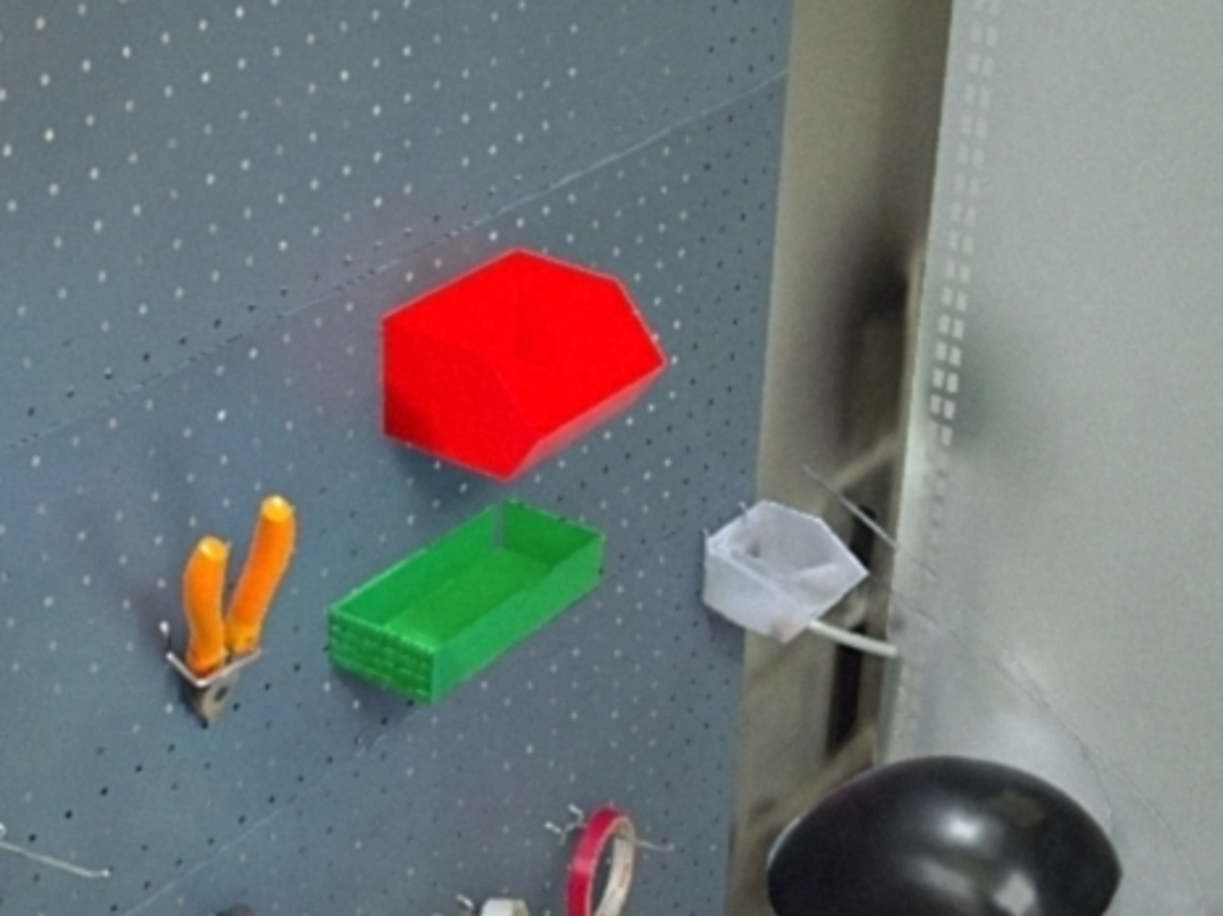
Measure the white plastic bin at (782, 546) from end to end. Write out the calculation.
Actual size ~ 10.3 cm
Endpoints: (713, 615), (821, 521)
Size in pixels = sqrt((821 - 713)**2 + (615 - 521)**2) = 143 px
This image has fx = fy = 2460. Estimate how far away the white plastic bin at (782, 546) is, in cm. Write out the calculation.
Depth = focal length * actual size / size in pixels = 2460 * 10.3 / 143 = 177.2 cm
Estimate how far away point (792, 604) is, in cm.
169.5
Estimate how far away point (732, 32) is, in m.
1.531
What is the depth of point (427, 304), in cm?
134.7
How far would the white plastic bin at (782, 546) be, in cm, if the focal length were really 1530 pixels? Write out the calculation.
Depth = focal length * actual size / size in pixels = 1530 * 10.3 / 143 = 110.2 cm
